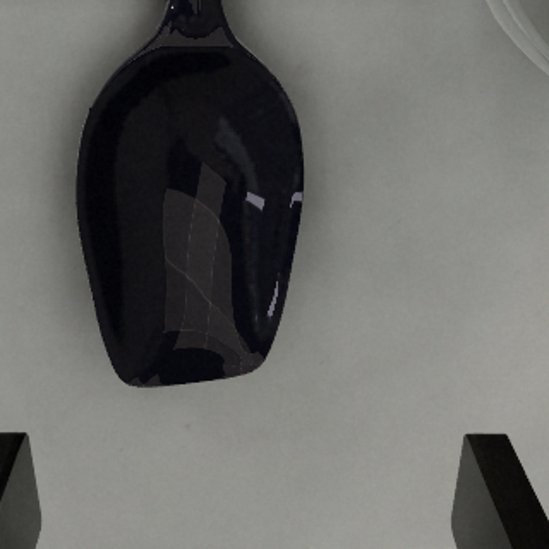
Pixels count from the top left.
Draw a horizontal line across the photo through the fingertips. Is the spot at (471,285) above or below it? Above.
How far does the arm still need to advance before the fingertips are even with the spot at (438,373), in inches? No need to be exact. 5 in.
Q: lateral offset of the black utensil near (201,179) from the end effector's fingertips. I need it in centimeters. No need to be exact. Left by 1 cm.
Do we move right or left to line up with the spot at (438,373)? Right.
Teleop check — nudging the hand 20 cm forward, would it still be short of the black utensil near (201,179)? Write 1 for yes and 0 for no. 0
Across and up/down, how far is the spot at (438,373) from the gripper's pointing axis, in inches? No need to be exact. Right by 3 in, down by 3 in.
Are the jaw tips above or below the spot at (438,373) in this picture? Below.
